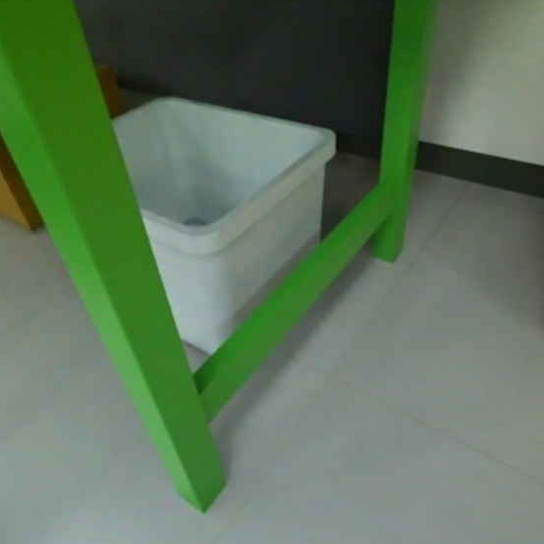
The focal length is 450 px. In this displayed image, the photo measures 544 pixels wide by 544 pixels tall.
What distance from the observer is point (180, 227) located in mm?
590

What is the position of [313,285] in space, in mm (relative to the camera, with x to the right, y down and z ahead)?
(62, 21, 672)

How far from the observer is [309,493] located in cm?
61.4

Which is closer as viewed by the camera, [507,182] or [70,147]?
[70,147]

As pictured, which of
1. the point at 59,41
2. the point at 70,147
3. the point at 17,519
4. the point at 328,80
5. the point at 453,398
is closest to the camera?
the point at 59,41

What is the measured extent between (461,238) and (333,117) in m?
0.416

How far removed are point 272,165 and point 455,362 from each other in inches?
19.57

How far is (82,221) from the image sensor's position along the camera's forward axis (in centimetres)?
29.5

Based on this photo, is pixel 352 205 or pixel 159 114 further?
pixel 352 205

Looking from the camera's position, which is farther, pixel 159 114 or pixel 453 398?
pixel 159 114

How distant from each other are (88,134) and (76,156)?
15mm

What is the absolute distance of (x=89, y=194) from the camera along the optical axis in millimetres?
293

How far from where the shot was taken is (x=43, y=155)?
26.3 cm

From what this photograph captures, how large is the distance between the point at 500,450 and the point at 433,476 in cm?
10.7

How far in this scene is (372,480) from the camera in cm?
62.0

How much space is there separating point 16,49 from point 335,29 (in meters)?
0.877

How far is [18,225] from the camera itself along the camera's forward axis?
118.7 centimetres

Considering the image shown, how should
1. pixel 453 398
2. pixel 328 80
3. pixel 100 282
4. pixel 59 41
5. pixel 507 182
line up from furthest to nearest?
pixel 507 182 → pixel 328 80 → pixel 453 398 → pixel 100 282 → pixel 59 41

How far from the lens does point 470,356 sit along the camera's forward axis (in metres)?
0.762

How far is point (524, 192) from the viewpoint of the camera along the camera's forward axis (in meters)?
1.114

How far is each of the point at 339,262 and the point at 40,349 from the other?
58.1cm

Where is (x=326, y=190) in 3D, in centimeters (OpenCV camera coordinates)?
(14.6, -22.1, 120.5)

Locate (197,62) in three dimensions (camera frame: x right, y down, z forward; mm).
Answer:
(-203, -574, 1230)
